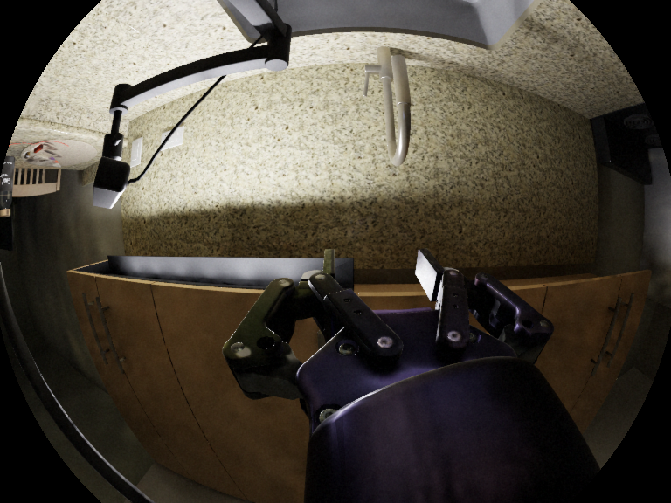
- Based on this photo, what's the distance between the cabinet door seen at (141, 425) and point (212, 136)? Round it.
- 43 inches
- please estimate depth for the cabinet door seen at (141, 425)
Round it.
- 20 inches
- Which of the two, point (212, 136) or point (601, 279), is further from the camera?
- point (212, 136)
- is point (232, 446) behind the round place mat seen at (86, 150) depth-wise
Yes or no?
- no
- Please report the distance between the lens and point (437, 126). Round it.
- 22 inches
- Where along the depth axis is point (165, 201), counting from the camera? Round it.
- 26 inches
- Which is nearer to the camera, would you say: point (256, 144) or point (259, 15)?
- point (259, 15)
